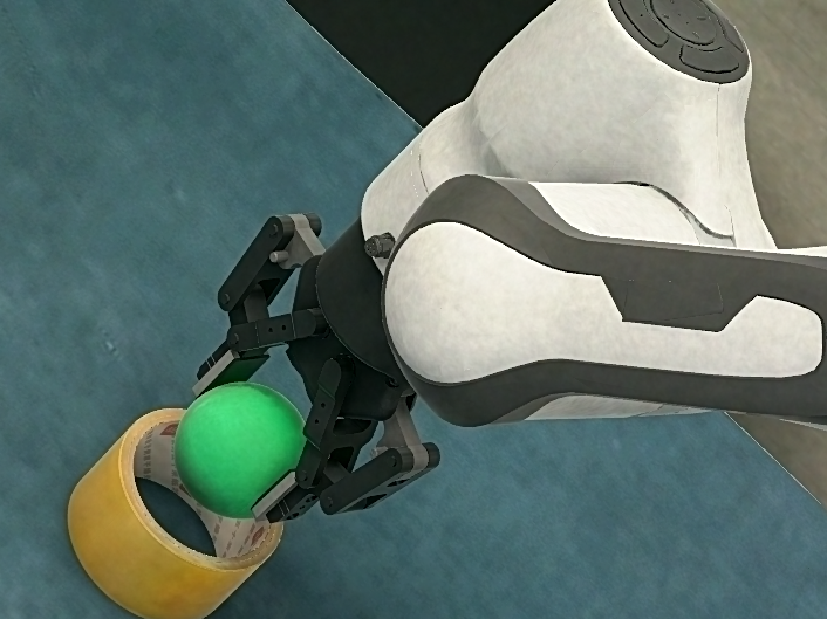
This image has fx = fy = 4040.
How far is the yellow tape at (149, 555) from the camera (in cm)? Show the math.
Actual span: about 9.0 cm
Opposite edges: (102, 456), (231, 593)
Span in the image = sqrt((231 - 102)^2 + (593 - 456)^2) = 188 px
Depth = focal length * actual span / span in the image = 4040 * 9.0 / 188 = 193.4 cm
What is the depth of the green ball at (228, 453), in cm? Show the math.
Actual span: about 6.3 cm
Opposite edges: (192, 497), (279, 393)
Span in the image = sqrt((279 - 192)^2 + (497 - 393)^2) = 136 px
Depth = focal length * actual span / span in the image = 4040 * 6.3 / 136 = 187.1 cm
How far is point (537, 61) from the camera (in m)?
1.666
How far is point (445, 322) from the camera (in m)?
1.587
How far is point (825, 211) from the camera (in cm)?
366.9
